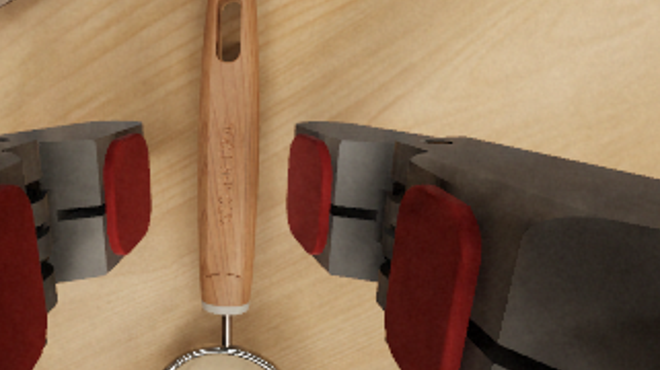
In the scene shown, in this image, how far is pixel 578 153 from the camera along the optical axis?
212mm

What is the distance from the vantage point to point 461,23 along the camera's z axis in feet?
0.613

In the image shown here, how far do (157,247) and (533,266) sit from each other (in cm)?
15.9

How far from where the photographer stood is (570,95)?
205 mm

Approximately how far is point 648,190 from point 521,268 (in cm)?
2.0

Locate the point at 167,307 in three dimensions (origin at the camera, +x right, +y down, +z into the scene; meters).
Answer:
(-0.075, 0.055, 0.186)

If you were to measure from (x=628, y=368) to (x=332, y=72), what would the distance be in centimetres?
14.6

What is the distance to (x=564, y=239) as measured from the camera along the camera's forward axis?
5.2 cm

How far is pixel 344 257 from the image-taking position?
0.113 m

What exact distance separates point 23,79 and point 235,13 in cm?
8.4

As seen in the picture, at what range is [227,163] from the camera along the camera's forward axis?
6.20 inches

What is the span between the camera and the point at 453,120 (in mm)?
196

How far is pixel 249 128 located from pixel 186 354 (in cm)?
9.7

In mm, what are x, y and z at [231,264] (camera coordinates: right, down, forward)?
(-39, 30, 162)

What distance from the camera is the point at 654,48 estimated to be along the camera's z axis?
0.681 ft

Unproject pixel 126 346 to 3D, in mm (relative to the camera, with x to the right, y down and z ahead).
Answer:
(-96, 75, 186)

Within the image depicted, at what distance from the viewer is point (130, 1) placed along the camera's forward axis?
0.155 metres
